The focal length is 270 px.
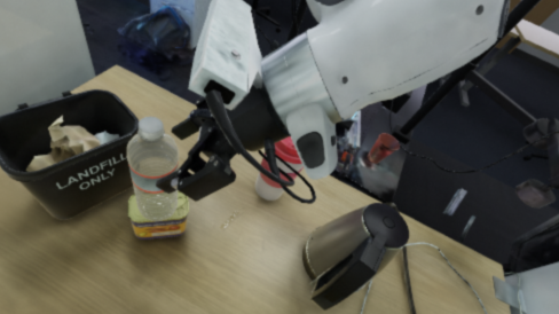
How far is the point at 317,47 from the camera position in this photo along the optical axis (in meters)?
0.226

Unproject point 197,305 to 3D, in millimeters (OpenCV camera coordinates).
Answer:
(-146, 259, 421)

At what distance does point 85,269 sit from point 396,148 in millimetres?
875

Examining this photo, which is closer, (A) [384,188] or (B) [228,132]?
(B) [228,132]

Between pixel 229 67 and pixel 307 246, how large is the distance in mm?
431

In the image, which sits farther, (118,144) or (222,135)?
(118,144)

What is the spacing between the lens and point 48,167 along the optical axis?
0.326m

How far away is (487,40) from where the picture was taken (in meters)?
0.211

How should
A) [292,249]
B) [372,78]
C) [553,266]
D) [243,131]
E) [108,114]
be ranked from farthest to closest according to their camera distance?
[553,266], [292,249], [108,114], [243,131], [372,78]

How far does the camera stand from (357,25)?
0.709 feet

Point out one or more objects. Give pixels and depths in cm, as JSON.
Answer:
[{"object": "clear water bottle", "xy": [152, 199], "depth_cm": 35.8}, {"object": "red cup", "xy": [388, 143], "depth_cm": 92.7}, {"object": "tin can", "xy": [170, 229], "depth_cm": 45.2}]

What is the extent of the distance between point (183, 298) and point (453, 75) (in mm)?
963

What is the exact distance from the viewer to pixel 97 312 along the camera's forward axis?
36.5 cm

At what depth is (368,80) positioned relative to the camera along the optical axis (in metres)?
0.225

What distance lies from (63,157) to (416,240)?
0.771 metres

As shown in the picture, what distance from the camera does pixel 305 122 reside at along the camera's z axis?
0.240 metres

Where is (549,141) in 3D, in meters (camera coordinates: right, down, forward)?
(0.614, -0.026, 0.703)

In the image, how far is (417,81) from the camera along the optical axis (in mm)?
229
